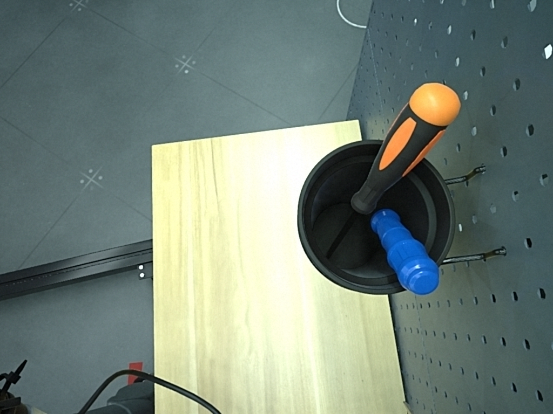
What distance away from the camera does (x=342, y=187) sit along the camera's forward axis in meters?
0.302

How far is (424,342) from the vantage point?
0.381 m

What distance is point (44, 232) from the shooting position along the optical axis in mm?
1206

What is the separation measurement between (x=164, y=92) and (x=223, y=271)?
3.197 ft

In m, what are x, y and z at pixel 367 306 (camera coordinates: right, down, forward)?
(0.114, 0.126, 0.493)

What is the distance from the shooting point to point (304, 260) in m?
0.513

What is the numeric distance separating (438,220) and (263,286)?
11.93 inches

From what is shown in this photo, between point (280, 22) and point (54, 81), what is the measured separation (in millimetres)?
804

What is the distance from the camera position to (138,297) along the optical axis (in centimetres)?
113.5

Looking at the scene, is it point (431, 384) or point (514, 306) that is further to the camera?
point (431, 384)

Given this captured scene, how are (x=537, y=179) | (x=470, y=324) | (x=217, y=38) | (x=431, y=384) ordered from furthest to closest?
(x=217, y=38) > (x=431, y=384) > (x=470, y=324) > (x=537, y=179)

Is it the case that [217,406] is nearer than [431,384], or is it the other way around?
[431,384]

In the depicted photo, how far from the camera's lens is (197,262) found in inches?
20.50

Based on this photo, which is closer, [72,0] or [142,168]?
[142,168]

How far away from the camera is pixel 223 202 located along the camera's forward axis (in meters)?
0.541

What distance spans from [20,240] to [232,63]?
0.876 m

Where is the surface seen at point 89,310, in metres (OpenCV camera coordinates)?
(-0.539, 0.299, 1.133)

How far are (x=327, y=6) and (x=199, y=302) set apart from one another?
122.5 cm

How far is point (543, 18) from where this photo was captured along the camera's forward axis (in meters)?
0.170

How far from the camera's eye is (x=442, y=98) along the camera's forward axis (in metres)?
0.192

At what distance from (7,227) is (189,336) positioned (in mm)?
1024

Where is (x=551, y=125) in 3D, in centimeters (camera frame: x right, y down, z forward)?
(12.0, -3.6, 17.1)

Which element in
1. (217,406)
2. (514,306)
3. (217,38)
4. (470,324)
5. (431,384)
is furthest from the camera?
(217,38)
